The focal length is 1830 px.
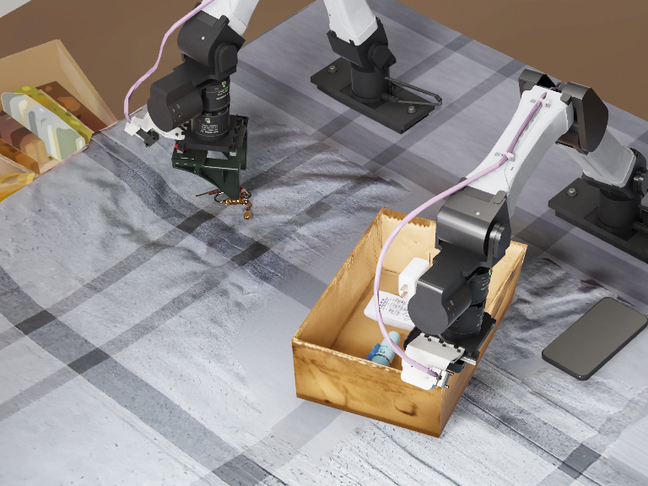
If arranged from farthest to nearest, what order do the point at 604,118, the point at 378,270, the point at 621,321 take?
the point at 621,321 > the point at 604,118 > the point at 378,270

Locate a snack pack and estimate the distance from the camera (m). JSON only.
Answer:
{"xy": [66, 100], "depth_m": 3.345}

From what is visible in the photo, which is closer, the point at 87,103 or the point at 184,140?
the point at 184,140

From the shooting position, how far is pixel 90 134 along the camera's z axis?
10.609ft

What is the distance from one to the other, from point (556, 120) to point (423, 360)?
1.127 feet

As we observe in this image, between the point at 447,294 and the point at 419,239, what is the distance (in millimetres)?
438

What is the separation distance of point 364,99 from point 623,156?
54.9cm

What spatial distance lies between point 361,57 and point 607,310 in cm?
58.9

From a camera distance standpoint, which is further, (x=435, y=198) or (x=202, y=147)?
(x=202, y=147)

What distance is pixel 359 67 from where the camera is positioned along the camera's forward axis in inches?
114.91

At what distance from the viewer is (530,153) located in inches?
88.65

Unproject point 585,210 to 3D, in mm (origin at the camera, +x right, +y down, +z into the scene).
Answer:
(389, -48, 2712)

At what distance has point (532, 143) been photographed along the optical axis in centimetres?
225.4

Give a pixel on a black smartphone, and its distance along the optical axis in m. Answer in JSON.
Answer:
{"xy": [603, 337], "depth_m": 2.530}

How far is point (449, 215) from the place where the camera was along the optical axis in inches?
86.80

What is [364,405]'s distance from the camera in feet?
7.983

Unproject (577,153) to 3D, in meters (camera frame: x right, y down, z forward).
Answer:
(0.337, -0.119, 2.429)

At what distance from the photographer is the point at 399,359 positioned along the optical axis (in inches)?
99.51

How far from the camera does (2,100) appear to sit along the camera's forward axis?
3.348 metres
